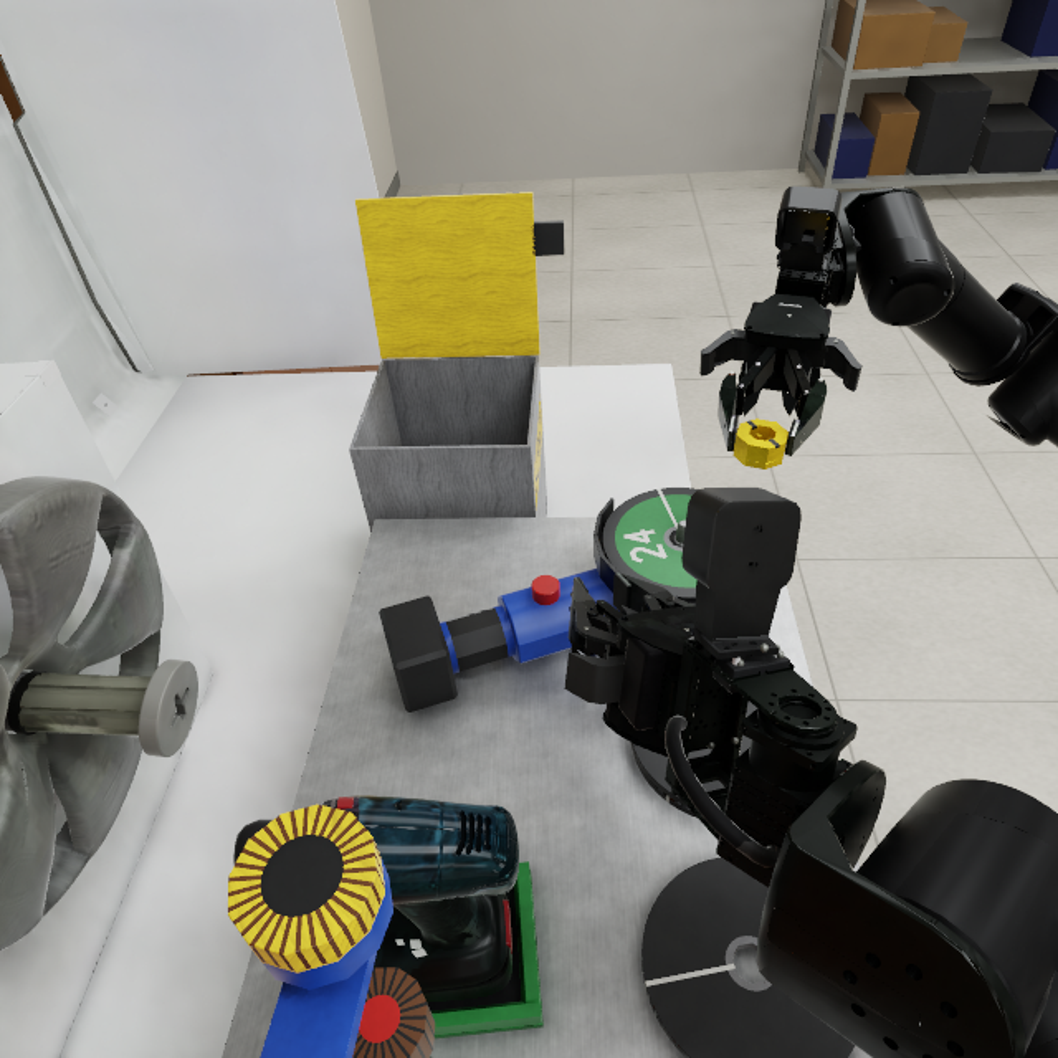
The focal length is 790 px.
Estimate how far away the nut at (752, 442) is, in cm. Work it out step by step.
Physical size ≈ 4.2 cm
Edge pixels: (735, 439), (784, 448)
Apparent size = sqrt((784 - 735)^2 + (448 - 439)^2) = 50 px
Distance from the camera = focal length * physical size / apparent size = 790 * 4.2 / 50 = 66.4 cm
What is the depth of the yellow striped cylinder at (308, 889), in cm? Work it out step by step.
Physical size ≈ 5.4 cm
Edge pixels: (261, 828), (365, 962)
Apparent size = sqrt((365 - 261)^2 + (962 - 828)^2) = 170 px
Distance from the camera = focal length * physical size / apparent size = 790 * 5.4 / 170 = 25.1 cm
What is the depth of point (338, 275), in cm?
128.0
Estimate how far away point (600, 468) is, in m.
1.15
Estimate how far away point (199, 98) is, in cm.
109.7
